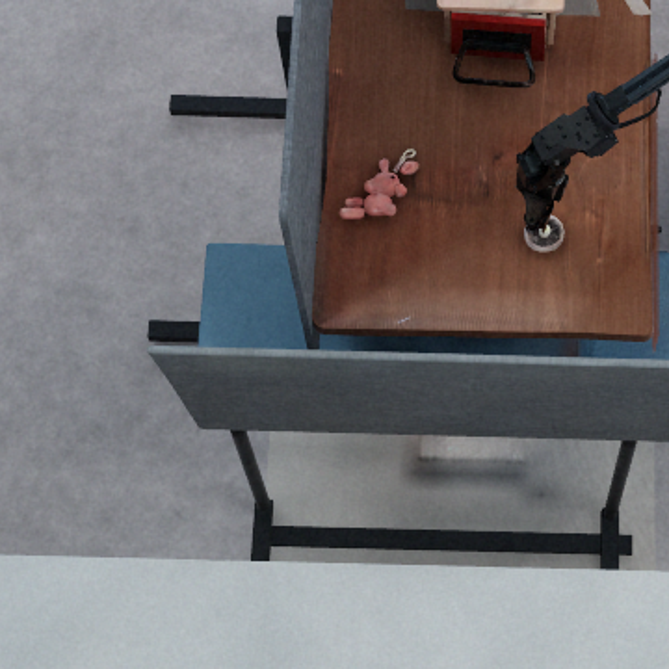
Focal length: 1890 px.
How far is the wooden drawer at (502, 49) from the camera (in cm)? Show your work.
Physical size ≈ 11.8 cm
Endpoints: (452, 49), (544, 49)
Size in the image = 544 - 452 = 92 px
Depth = focal length × physical size / size in the image = 1890 × 11.8 / 92 = 242.4 cm
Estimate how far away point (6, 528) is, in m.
2.87
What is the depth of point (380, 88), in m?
2.38
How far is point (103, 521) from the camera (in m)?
2.88
